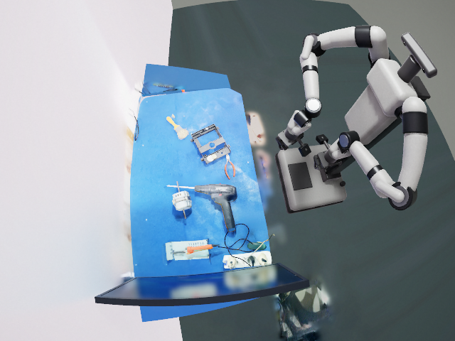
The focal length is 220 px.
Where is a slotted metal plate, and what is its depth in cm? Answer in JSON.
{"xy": [170, 245], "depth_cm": 90.2}
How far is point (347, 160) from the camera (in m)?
1.217
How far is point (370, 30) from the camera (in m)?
0.558
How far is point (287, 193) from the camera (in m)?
1.567
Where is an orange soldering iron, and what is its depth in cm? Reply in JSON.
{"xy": [197, 249], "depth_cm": 87.1}
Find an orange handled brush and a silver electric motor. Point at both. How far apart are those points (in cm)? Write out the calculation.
Orange handled brush: at (180, 130), depth ≈ 107.8 cm
Silver electric motor: at (180, 199), depth ≈ 90.1 cm
Difference across the image ≈ 32.0 cm
Depth difference = 107.8 - 90.1 = 17.7 cm
Total distance = √(difference across the image² + depth difference²) = √(32.0² + 17.7²) = 36.6 cm
